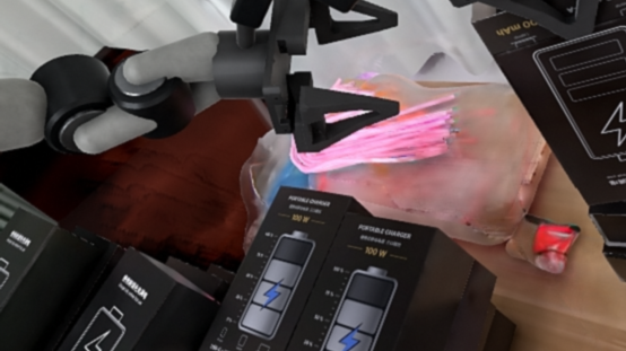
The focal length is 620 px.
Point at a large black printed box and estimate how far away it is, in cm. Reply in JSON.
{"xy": [390, 342], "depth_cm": 46.4}
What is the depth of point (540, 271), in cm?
69.4
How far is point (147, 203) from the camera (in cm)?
182.5
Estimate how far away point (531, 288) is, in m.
0.689
